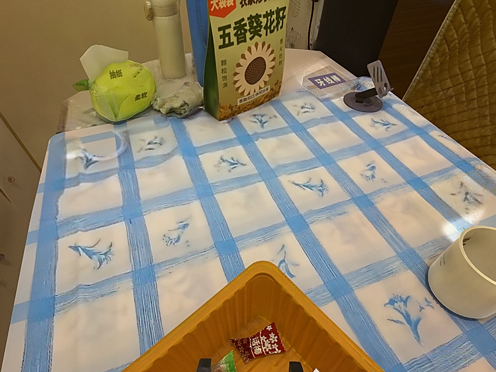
Is the robot's tool lined up with the surface at (267, 337), allowing 31mm of error? Return JSON.
Answer: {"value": false}
aligned with the red patterned candy seen at (267, 338) within 29mm? Return JSON.
Answer: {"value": false}
Shift needed to aim at the surface at (477, 230), excluding any forward motion in mm? Return JSON. Use signs: + is right and down.
Answer: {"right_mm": 269, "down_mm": -47}
What forward distance along the approach axis separates the fingertips from the red patterned candy seen at (267, 338) in mm? Return JSON.
Answer: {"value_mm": 135}
